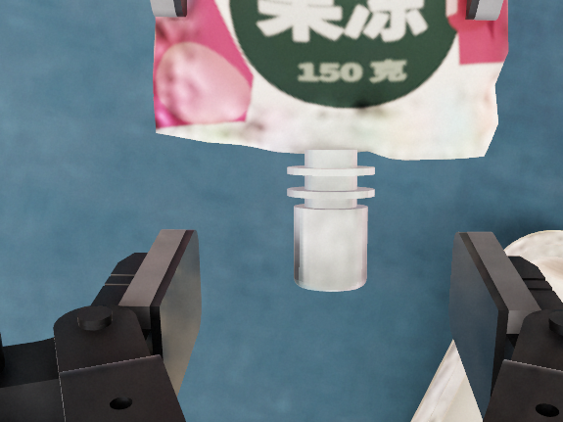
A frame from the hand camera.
Measured from the camera, the spot at pixel (312, 285) is 17.1 cm away.
Measured point to point, the spot at pixel (164, 389) and the spot at pixel (149, 288) are 4.1 cm apart.
Relative to the camera, the spot at pixel (458, 369) sits at a depth of 35.3 cm.
The depth at the spot at pixel (139, 306) is 12.0 cm.
Depth comparison of the spot at pixel (164, 389) and the spot at pixel (217, 45): the farther is the spot at pixel (217, 45).
The spot at pixel (359, 243) appears at a camera distance of 17.2 cm.
The actual distance between the spot at pixel (359, 243) and the spot at pixel (312, 285) is close to 1.4 cm.
Measured from the camera, the spot at pixel (149, 288) is 12.6 cm away.
